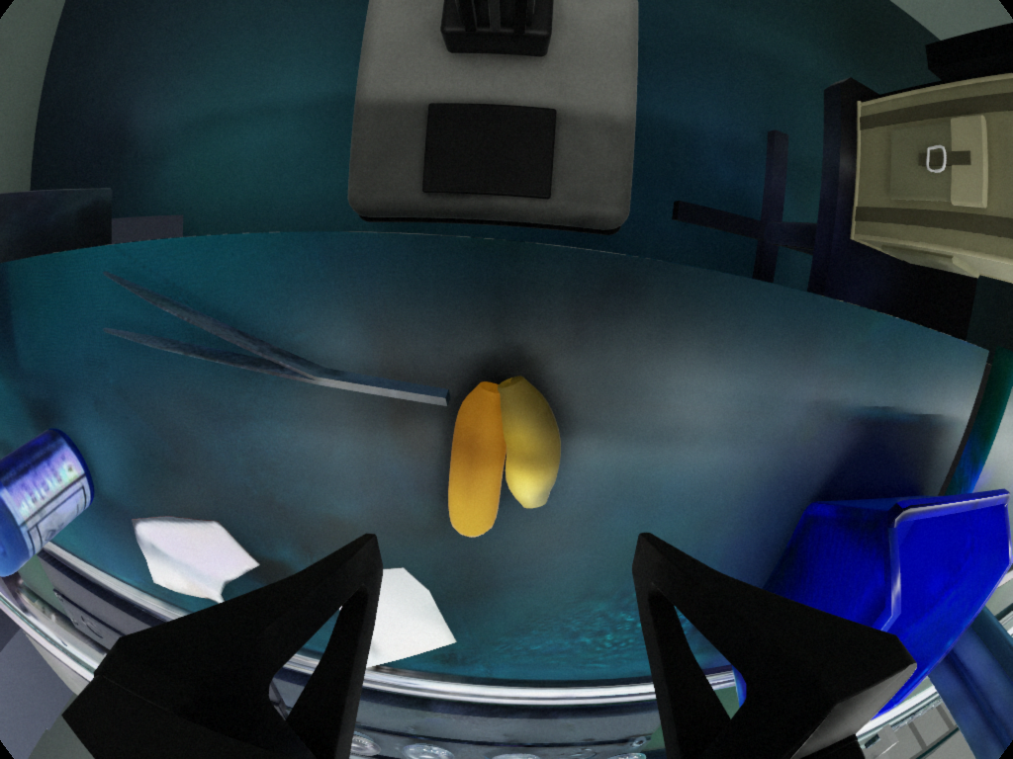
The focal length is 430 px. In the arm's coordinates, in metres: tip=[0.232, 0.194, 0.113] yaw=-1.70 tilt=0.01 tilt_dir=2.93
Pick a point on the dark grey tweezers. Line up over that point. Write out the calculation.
Dark grey tweezers: at (324, 376)
Where the gripper would land: (507, 476)
Error right in the image: about -0.063 m
Error up in the image: about 0.036 m
Image right, in the arm's axes = (cos(yaw), sin(yaw)) = (cos(-1.70), sin(-1.70)) = (-0.129, -0.992)
Image up, in the arm's axes = (-sin(yaw), cos(yaw)) = (0.992, -0.129)
Move = error right * image right + error up * image up = -0.063 * (-0.129, -0.992) + 0.036 * (0.992, -0.129) = (0.044, 0.058) m
Goal = tip + move = (0.232, 0.194) + (0.044, 0.058) = (0.276, 0.252) m
Distance to move = sqrt(0.044^2 + 0.058^2) = 0.073 m
Already lined up (within 0.02 m)? 0.073 >= 0.02, so no
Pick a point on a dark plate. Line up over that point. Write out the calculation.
Dark plate: at (79, 595)
Where the gripper would land: (507, 476)
Error right in the image: about -0.365 m
Error up in the image: about -0.160 m
Image right, in the arm's axes = (cos(yaw), sin(yaw)) = (cos(-1.70), sin(-1.70)) = (-0.129, -0.992)
Image up, in the arm's axes = (-sin(yaw), cos(yaw)) = (0.992, -0.129)
Move = error right * image right + error up * image up = -0.365 * (-0.129, -0.992) + (-0.160) * (0.992, -0.129) = (-0.112, 0.383) m
Goal = tip + move = (0.232, 0.194) + (-0.112, 0.383) = (0.120, 0.577) m
Distance to move = sqrt((-0.112)^2 + 0.383^2) = 0.399 m
Already lined up (within 0.02 m)? 0.399 >= 0.02, so no
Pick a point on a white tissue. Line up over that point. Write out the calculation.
White tissue: at (187, 551)
Where the gripper would land: (507, 476)
Error right in the image: about -0.178 m
Error up in the image: about -0.068 m
Image right, in the arm's axes = (cos(yaw), sin(yaw)) = (cos(-1.70), sin(-1.70)) = (-0.129, -0.992)
Image up, in the arm's axes = (-sin(yaw), cos(yaw)) = (0.992, -0.129)
Move = error right * image right + error up * image up = -0.178 * (-0.129, -0.992) + (-0.068) * (0.992, -0.129) = (-0.044, 0.185) m
Goal = tip + move = (0.232, 0.194) + (-0.044, 0.185) = (0.188, 0.379) m
Distance to move = sqrt((-0.044)^2 + 0.185^2) = 0.190 m
Already lined up (within 0.02 m)? 0.190 >= 0.02, so no
